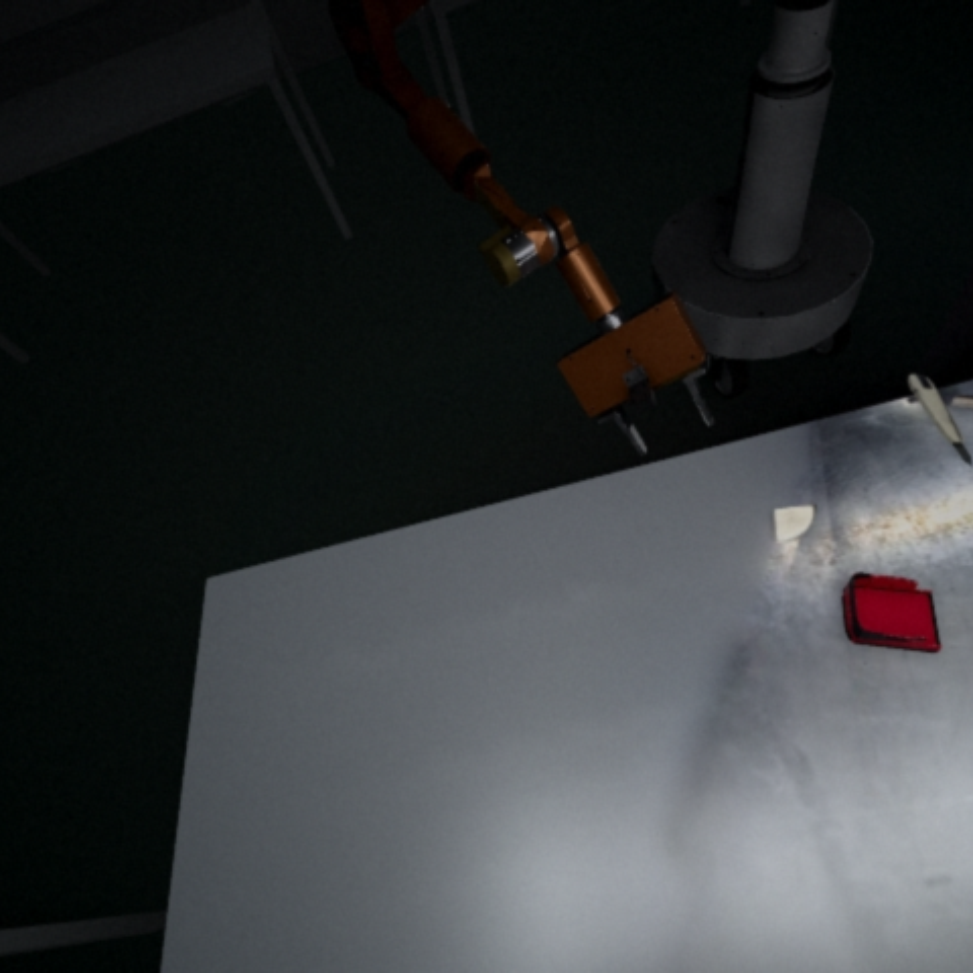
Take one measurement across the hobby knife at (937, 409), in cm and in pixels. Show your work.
Real size ≈ 15.7 cm
Edge pixels: (914, 375), (972, 462)
Size in the image = √((972 − 914)² + (462 − 375)²) = 105 px
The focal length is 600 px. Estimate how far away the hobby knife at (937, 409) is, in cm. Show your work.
Distance from the camera = focal length × real size / size in the image = 600 × 15.7 / 105 = 89.7 cm
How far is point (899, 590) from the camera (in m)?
0.74
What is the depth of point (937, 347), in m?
1.40
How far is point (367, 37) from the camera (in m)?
0.69
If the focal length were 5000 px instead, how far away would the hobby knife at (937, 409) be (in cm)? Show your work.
Distance from the camera = focal length × real size / size in the image = 5000 × 15.7 / 105 = 747.6 cm
